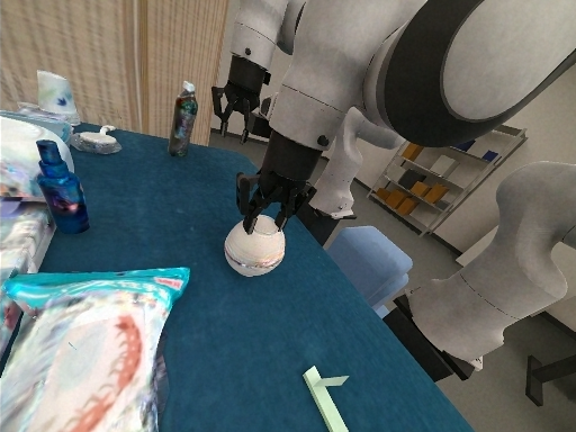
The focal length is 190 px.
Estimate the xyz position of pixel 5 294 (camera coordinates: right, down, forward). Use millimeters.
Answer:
(-290, 80, 192)

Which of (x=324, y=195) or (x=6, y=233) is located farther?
(x=324, y=195)

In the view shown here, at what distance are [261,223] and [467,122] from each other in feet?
0.93

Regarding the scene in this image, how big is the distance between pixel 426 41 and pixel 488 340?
52.1 centimetres

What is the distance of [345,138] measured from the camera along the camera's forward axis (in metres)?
0.61

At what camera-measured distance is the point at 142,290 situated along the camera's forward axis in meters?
0.23

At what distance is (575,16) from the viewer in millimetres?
100

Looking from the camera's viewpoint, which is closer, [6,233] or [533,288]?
[6,233]

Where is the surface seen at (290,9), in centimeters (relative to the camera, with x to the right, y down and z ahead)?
(0.5, -39.8, 36.2)

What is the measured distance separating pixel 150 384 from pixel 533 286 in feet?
1.83

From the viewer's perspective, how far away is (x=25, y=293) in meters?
0.20

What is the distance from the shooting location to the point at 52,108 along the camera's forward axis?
530 mm

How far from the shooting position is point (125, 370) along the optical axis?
0.19 meters

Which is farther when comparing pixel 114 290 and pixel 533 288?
pixel 533 288

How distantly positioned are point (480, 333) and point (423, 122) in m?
0.46

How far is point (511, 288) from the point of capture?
0.32 m

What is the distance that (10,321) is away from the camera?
199 millimetres
